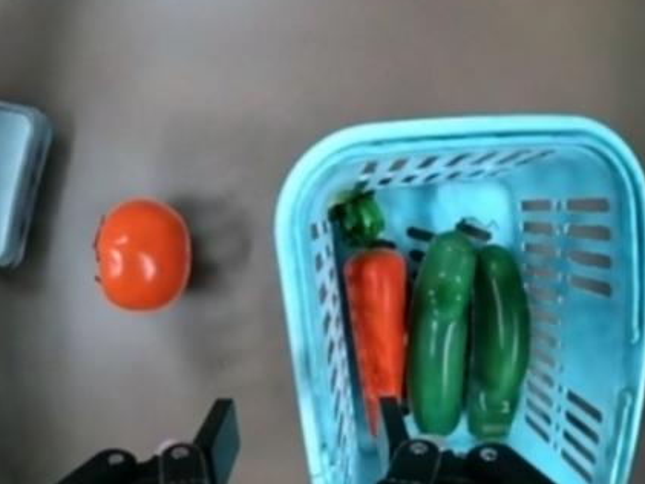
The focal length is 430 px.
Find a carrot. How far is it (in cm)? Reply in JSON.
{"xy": [380, 365], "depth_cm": 31.7}
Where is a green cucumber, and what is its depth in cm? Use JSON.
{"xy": [495, 304], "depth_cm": 30.1}
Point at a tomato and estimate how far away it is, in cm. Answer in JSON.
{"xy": [130, 244], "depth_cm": 25.5}
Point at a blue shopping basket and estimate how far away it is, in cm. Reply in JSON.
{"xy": [608, 170], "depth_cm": 18.5}
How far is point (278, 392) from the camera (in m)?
0.366
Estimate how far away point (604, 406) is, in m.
0.220
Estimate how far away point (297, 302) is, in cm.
19.1
